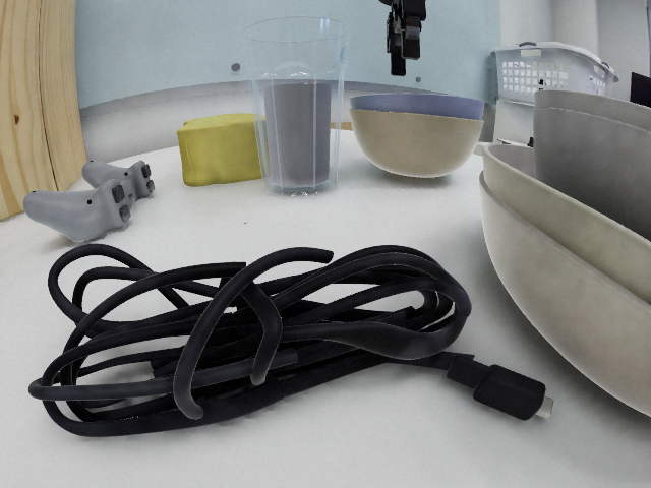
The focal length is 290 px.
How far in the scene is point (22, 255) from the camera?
0.158m

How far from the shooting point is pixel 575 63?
29.16 inches

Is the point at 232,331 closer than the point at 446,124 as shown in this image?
Yes

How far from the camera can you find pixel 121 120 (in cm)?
58.9

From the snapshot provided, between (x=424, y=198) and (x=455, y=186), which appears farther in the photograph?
(x=455, y=186)

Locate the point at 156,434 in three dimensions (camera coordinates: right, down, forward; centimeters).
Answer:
(-5.1, 5.7, 6.4)

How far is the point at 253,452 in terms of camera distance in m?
0.063

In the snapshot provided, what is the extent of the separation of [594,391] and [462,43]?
1588 mm

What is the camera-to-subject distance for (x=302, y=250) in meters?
0.077

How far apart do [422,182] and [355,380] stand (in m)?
0.248

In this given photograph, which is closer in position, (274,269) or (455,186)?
(274,269)

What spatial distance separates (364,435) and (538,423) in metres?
0.057

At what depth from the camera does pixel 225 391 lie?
0.253ft

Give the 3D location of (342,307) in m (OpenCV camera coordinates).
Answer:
(0.004, 0.017, 0.075)

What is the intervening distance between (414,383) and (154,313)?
4.36 inches

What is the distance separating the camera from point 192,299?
0.123 m

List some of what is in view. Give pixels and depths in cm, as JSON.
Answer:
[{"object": "cup", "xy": [306, 143], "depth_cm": 21.9}, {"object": "beige bowl", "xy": [446, 143], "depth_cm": 23.8}, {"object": "grey game controller", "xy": [60, 212], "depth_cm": 15.6}, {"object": "shallow beige dish", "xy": [581, 228], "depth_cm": 5.5}, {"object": "grey bowl", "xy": [628, 113], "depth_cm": 4.5}, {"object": "large beige dish", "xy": [614, 349], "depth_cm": 4.7}]

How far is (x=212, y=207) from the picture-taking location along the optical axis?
230 mm
